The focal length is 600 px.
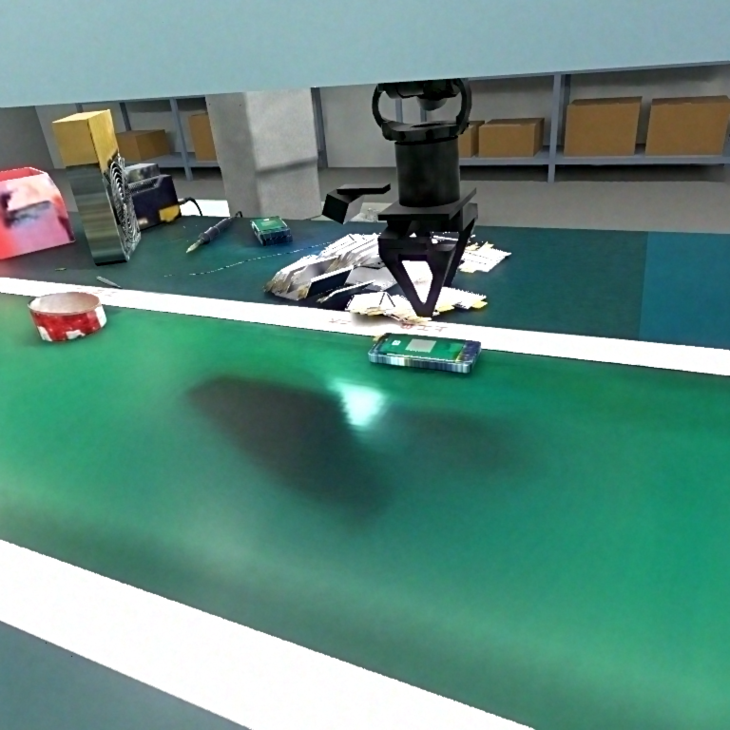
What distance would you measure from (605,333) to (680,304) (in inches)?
4.89

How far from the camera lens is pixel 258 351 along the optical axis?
2.264 ft

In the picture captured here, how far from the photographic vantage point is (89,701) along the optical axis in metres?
0.33

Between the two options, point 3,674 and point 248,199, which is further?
point 248,199

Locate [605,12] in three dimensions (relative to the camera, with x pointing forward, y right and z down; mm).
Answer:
(307, 123, -181)

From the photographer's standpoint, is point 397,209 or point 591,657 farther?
point 397,209

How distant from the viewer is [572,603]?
35.5cm

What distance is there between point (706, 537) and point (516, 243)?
2.114 feet

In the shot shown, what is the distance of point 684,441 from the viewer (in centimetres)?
48.0

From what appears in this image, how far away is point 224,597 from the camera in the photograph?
0.38 m

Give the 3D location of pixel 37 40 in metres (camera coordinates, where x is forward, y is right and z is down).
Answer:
(0.457, -0.251, -0.249)

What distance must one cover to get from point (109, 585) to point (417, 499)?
0.22 m

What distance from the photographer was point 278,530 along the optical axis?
0.43m

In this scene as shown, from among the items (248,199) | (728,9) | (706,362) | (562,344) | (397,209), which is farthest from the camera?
(248,199)

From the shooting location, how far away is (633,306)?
0.71 m

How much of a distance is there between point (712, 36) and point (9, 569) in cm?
53.0

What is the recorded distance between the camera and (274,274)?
924mm

